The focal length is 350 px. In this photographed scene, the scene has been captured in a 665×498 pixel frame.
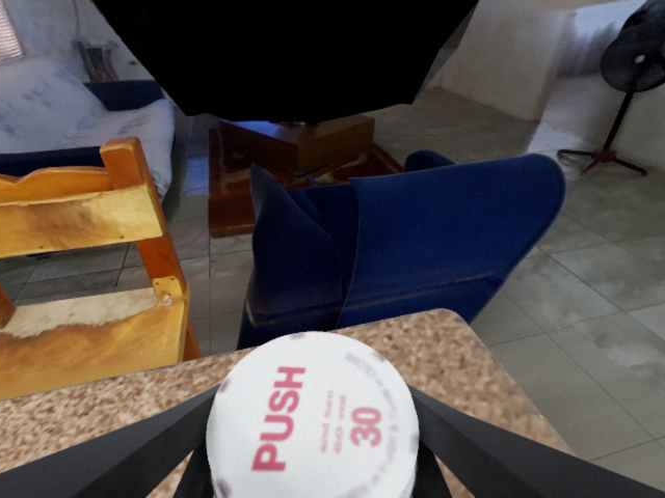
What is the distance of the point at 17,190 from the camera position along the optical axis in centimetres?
52.1

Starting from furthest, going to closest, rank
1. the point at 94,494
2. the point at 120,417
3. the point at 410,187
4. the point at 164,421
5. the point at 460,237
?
the point at 460,237
the point at 410,187
the point at 120,417
the point at 164,421
the point at 94,494

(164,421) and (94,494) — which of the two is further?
(164,421)

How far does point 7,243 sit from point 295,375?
682mm

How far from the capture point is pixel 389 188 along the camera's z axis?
0.854 meters

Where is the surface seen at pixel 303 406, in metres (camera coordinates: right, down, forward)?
(-0.008, 0.043, 0.095)

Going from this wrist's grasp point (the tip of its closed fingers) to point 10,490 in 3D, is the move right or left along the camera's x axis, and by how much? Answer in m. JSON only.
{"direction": "left", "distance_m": 0.037}

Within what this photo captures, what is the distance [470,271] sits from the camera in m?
1.018

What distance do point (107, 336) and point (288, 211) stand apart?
0.632 m

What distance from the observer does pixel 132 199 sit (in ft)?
1.844

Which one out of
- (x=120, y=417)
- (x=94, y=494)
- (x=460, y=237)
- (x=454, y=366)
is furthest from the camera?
(x=460, y=237)

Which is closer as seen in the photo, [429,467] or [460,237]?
[429,467]

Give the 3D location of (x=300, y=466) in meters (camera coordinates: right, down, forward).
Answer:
(-0.008, 0.052, 0.083)

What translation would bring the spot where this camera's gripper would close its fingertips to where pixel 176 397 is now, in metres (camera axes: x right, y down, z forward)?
(-0.128, 0.078, 0.180)

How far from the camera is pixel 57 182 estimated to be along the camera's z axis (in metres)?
0.530

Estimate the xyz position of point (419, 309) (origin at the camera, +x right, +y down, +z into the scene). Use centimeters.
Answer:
(25.5, 17.9, 104.4)

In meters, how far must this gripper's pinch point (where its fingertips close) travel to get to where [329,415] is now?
0.024

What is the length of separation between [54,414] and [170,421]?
0.302 meters

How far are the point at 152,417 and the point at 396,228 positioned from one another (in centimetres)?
81.5

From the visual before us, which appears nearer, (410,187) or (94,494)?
(94,494)

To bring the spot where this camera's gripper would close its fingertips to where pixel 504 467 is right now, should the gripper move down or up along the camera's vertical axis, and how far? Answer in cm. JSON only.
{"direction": "up", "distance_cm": 1.7}

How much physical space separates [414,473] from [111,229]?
633 millimetres

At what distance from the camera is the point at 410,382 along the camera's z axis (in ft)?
1.035

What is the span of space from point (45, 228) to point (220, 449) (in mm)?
645

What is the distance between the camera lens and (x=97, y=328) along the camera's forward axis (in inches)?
24.55

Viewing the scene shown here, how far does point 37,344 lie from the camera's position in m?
0.590

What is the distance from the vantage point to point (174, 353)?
58.2 cm
